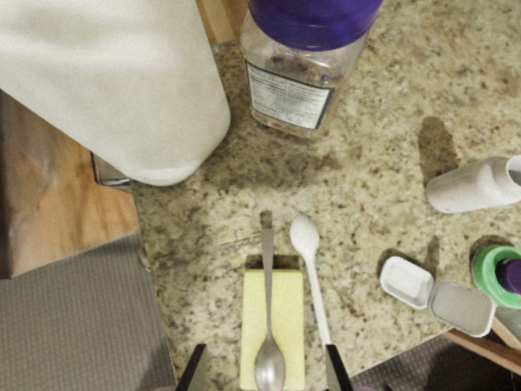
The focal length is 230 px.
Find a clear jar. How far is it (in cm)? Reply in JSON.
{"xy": [310, 83], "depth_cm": 21.7}
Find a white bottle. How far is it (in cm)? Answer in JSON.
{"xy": [485, 175], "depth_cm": 22.6}
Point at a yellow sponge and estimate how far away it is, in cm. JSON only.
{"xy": [287, 291], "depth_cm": 25.8}
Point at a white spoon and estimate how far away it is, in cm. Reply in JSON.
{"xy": [304, 226], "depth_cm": 28.7}
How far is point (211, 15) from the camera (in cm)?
50.8
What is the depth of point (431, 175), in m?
0.317
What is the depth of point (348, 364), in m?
0.257
